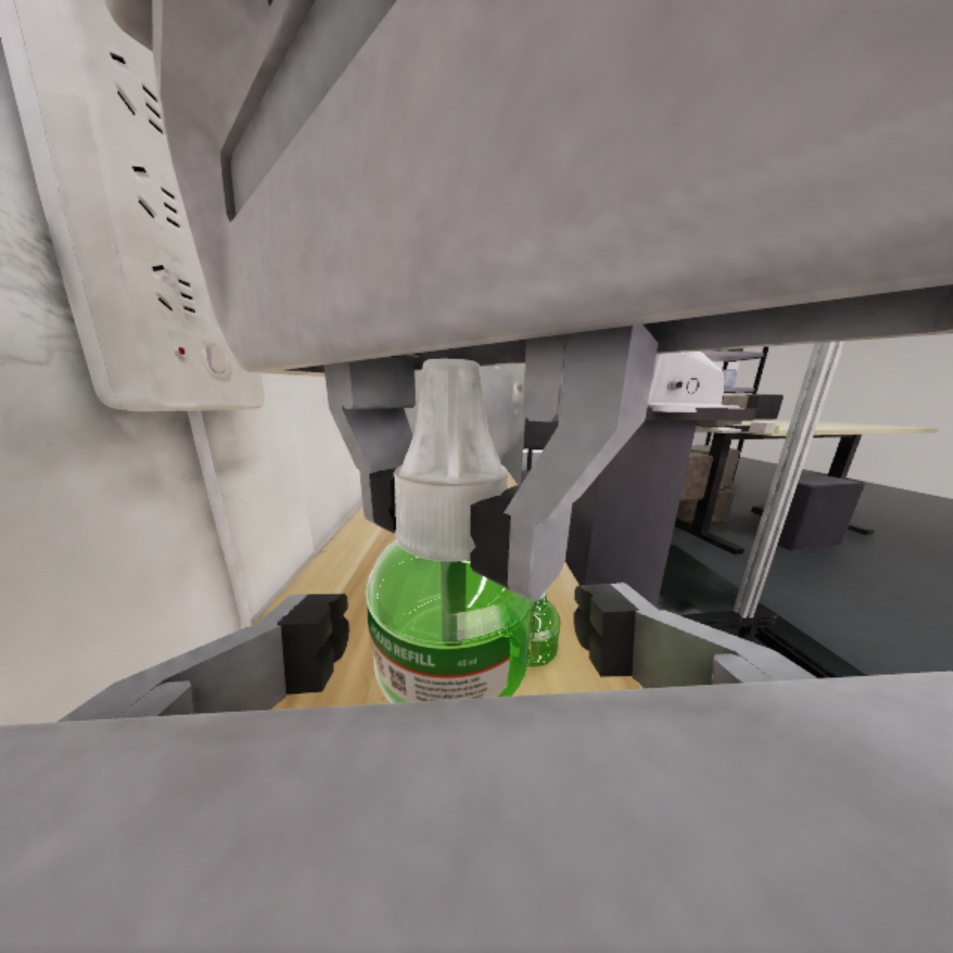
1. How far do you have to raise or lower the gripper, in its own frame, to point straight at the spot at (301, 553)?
down 72 mm
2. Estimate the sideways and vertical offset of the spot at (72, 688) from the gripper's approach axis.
left 184 mm, down 63 mm
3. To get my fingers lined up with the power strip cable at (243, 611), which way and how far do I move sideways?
left 176 mm
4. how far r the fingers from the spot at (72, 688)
200 mm
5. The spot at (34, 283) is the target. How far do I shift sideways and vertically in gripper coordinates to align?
left 187 mm, up 122 mm
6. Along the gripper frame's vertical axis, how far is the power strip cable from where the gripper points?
down 82 mm
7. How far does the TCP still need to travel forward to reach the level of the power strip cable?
143 mm
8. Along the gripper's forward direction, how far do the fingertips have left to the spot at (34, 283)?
60 mm
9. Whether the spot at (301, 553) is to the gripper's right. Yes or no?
no
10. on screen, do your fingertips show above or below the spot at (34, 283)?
below
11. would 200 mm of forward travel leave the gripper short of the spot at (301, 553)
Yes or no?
yes
